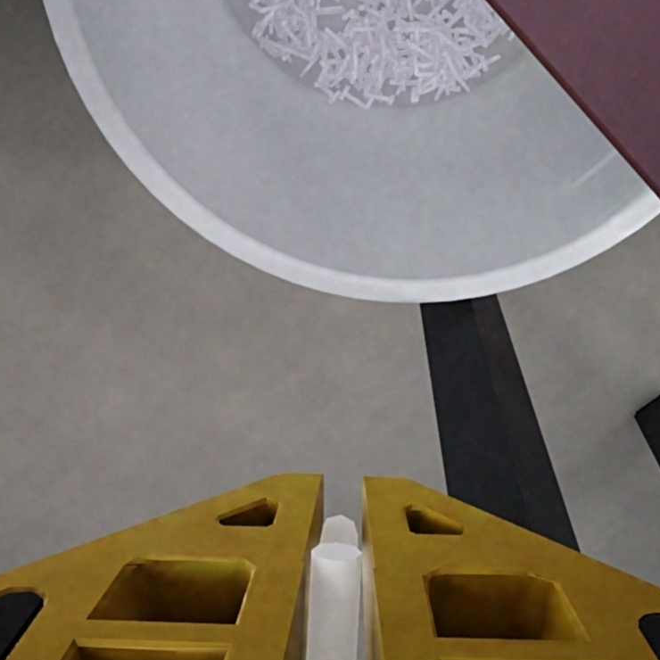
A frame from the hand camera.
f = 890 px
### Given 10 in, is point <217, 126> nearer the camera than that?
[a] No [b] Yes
a

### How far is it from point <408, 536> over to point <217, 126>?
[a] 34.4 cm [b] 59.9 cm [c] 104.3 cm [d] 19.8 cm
b

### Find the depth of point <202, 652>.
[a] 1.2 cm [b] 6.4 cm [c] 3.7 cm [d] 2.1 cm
b

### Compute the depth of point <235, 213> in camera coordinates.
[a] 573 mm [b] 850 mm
a

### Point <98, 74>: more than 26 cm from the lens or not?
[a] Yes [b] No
a

